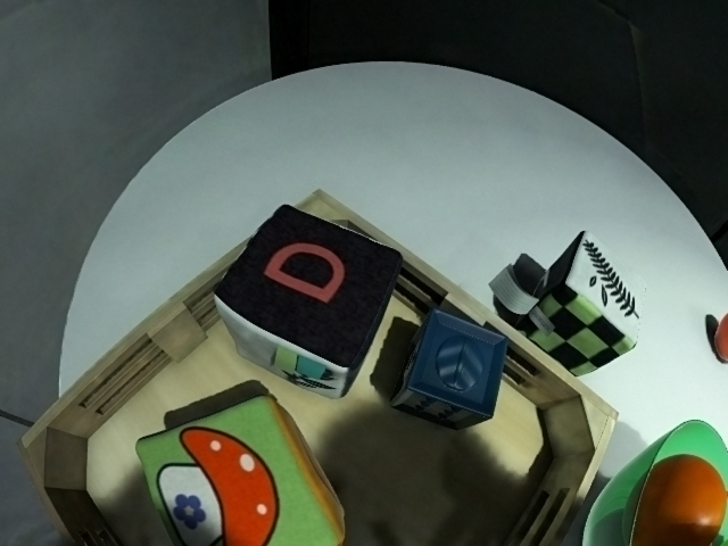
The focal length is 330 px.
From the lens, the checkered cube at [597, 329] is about 19.0 cm away.
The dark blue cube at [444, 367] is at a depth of 17.8 cm.
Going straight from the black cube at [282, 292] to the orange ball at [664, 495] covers 23.8 cm.
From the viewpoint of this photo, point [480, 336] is 19.2 cm away.
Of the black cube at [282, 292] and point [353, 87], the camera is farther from point [353, 87].
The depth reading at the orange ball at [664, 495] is 9.5 cm.
